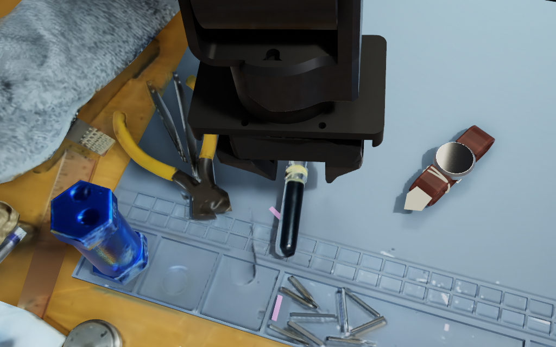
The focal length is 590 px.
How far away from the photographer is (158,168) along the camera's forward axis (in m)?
0.430

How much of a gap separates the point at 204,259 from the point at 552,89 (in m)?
0.287

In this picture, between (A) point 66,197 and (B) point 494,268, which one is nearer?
(A) point 66,197

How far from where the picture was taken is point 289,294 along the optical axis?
38.3cm

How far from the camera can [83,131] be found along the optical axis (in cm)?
46.4

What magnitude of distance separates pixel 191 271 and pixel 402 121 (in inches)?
7.44

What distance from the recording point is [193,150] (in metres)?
0.437

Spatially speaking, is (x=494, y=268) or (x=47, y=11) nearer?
(x=494, y=268)

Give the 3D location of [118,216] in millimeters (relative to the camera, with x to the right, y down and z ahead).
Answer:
(-95, 25, 352)

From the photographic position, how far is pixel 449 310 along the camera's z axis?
14.57 inches

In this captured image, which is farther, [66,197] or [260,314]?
[260,314]

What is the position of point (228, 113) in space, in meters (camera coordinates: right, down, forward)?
(-0.026, -0.032, 0.309)

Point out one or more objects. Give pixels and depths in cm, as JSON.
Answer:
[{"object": "brown strap watch", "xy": [435, 185], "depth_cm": 39.7}, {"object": "blue hexagonal column", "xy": [87, 228], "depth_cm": 33.4}, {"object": "black handled brush", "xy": [287, 236], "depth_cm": 38.8}, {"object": "yellow handled pliers", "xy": [207, 199], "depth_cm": 41.6}]

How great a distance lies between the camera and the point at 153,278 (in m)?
0.401

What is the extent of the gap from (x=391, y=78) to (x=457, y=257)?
15.2 centimetres

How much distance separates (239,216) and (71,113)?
165mm

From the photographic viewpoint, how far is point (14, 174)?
0.447 m

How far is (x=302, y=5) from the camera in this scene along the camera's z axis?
228 mm
